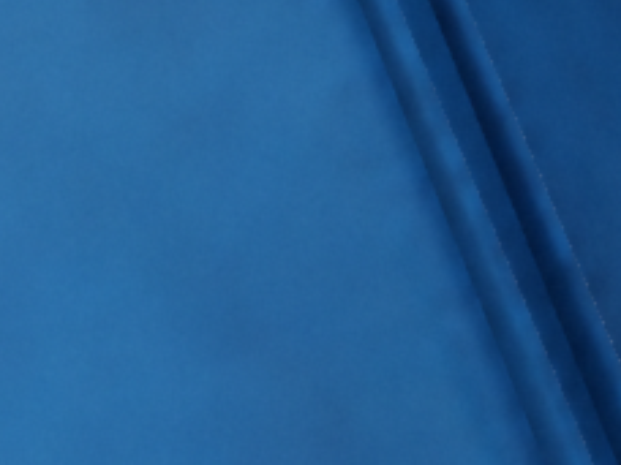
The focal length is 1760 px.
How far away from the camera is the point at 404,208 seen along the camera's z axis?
17.0 centimetres

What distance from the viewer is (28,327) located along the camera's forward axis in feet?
0.667

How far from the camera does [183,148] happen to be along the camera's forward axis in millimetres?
184

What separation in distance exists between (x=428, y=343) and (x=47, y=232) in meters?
0.050

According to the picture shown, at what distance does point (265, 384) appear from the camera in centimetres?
18.4

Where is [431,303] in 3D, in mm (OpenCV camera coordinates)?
(12, 7, 169)

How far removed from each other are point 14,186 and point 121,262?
0.055 feet

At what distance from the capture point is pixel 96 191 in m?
0.193

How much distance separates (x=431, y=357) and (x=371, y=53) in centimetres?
3.0

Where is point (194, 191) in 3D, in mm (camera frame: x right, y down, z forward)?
(-12, -4, 184)

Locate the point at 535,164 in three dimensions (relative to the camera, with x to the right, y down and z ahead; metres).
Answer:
(0.023, -0.007, 0.181)

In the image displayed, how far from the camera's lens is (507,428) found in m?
0.169

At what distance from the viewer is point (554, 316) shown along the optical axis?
18.0 centimetres

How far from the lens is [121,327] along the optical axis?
0.638 feet

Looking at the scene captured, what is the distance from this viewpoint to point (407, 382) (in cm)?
17.2
